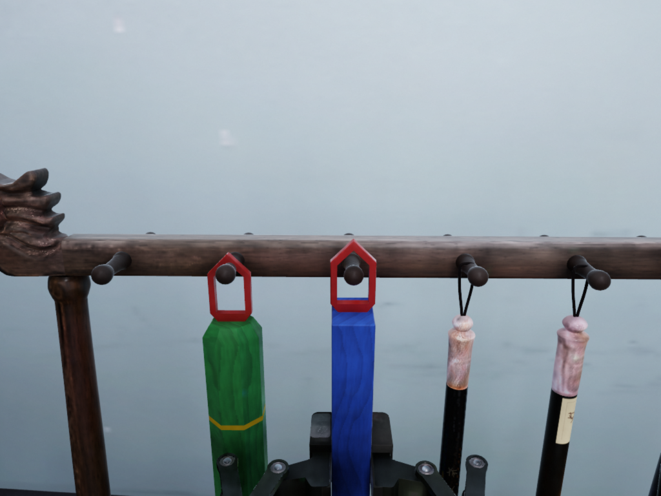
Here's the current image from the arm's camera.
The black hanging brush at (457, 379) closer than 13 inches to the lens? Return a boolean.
True

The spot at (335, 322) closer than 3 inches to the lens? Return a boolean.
False

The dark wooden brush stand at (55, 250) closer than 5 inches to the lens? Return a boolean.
False

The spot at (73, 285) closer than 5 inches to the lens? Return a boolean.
False

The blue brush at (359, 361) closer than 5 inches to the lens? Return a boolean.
False

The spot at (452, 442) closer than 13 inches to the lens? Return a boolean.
True

